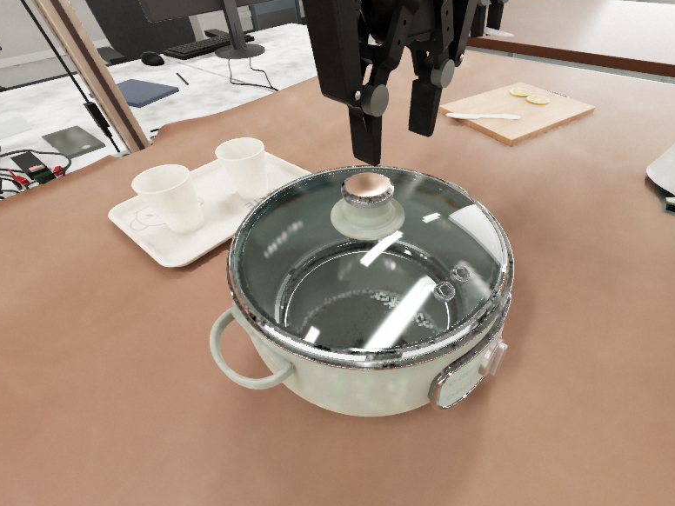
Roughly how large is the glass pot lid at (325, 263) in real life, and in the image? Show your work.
Real size ~ 22.4 cm
Edges: (228, 263), (507, 263)
Size in pixels = 507 - 228 = 279 px
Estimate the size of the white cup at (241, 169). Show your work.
Real size ~ 10.2 cm
Edges: (238, 138), (244, 198)
Size in pixels = sqrt((244 - 238)**2 + (198 - 138)**2) = 60 px
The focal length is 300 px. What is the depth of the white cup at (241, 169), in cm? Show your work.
Distance = focal length * real size / size in pixels = 300 * 10.2 / 60 = 51.0 cm
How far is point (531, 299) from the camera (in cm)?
39.6
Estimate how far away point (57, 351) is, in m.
0.353
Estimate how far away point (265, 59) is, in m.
1.146
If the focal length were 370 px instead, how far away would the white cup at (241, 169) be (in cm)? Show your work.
Distance = focal length * real size / size in pixels = 370 * 10.2 / 60 = 62.9 cm
